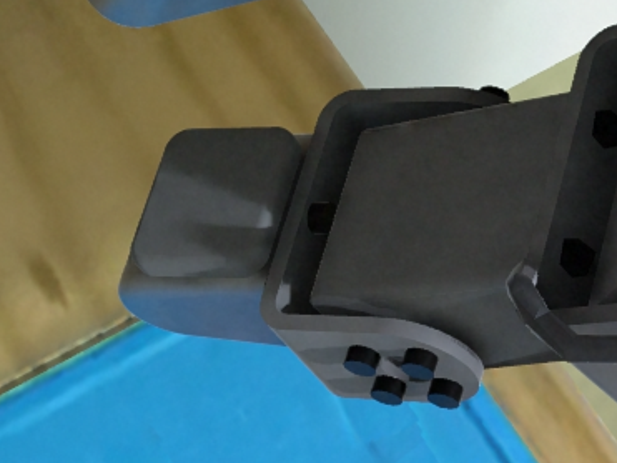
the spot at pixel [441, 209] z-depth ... 22.7 cm.
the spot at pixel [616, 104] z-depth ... 22.5 cm.
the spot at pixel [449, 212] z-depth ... 22.6 cm.
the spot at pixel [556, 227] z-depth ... 21.4 cm.
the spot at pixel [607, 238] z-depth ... 21.6 cm.
